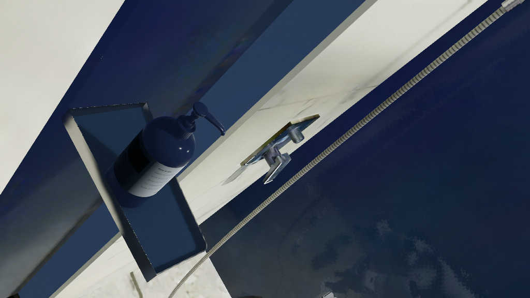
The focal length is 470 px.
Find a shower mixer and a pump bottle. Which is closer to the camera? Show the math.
Shower mixer: pixel (283, 138), depth ~ 108.3 cm
Pump bottle: pixel (143, 175), depth ~ 59.7 cm
Comparison: 59.7 < 108.3
Closer to the camera: pump bottle
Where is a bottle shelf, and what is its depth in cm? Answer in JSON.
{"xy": [164, 248], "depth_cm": 66.1}
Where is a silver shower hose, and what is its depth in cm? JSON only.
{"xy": [377, 110], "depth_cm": 106.5}
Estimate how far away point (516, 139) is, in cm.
128.0
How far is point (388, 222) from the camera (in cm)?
155.3
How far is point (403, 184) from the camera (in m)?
1.50
